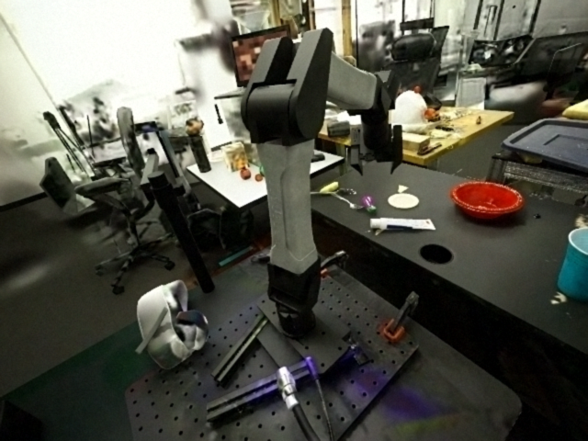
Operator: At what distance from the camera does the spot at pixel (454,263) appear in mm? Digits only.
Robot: 648
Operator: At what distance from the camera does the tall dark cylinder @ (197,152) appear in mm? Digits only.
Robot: 1601
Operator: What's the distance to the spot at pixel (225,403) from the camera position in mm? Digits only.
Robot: 427
